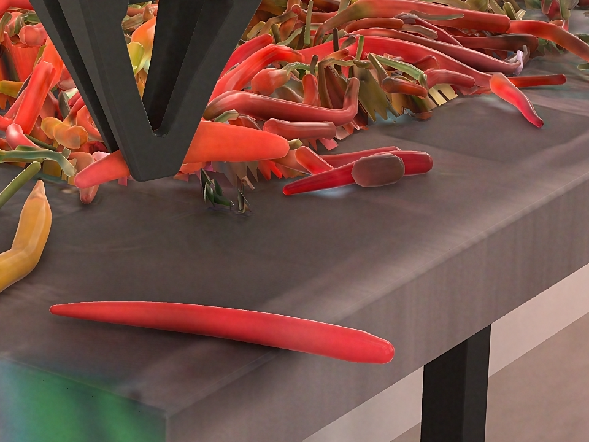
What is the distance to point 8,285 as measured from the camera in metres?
0.795

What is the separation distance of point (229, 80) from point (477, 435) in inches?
50.16

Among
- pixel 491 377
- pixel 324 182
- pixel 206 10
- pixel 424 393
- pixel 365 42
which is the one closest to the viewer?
pixel 206 10

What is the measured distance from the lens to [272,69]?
0.928 metres

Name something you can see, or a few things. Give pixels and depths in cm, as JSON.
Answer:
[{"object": "long red chili", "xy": [380, 352], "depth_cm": 74.2}]

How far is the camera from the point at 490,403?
2.410m

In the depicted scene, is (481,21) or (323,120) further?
(481,21)

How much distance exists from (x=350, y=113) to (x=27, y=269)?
171 mm

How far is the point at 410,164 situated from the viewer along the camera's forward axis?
2.929ft

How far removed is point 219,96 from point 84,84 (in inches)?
4.44

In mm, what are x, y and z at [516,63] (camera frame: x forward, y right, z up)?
(1006, 85, 60)

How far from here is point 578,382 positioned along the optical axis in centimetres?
245.8

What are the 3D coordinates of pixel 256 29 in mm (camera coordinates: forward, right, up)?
(989, -14, 72)

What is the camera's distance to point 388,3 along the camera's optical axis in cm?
99.7

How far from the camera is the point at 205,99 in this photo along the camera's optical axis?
786 millimetres

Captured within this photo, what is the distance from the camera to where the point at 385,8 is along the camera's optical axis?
996 millimetres

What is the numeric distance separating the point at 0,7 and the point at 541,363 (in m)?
1.594

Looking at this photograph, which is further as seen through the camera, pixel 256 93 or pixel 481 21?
pixel 481 21
